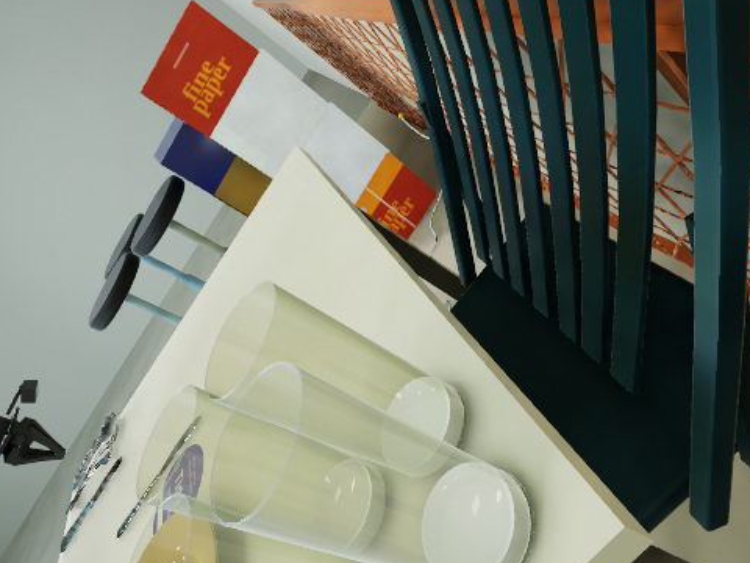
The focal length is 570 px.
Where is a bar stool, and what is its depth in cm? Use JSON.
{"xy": [144, 243], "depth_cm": 205.4}
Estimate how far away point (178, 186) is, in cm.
207.9
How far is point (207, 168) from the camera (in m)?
1.91
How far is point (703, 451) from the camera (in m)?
0.45
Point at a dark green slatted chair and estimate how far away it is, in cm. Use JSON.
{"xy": [563, 288], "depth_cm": 60.1}
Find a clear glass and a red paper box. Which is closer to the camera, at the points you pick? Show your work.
Clear glass: pixel (474, 526), depth ≈ 25.6 cm
Red paper box: pixel (196, 50), depth ≈ 155.6 cm
Comparison: 25.6 < 155.6
Closer to the camera: clear glass
